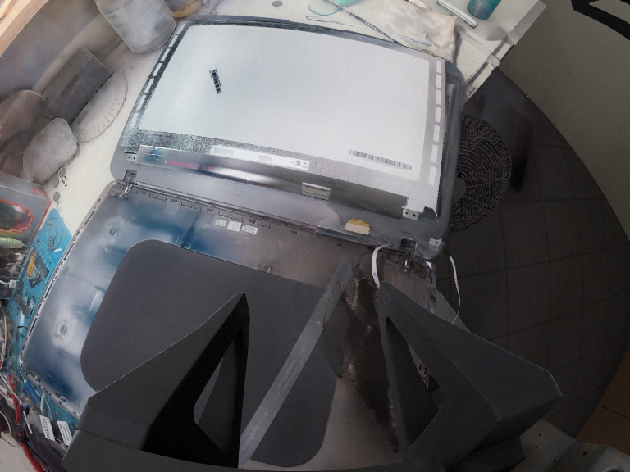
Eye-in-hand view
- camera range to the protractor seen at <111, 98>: 29.6 cm
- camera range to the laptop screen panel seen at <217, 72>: 27.6 cm
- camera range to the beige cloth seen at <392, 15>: 30.5 cm
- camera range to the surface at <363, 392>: 20.5 cm
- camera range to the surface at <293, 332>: 22.5 cm
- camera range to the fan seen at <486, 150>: 76.8 cm
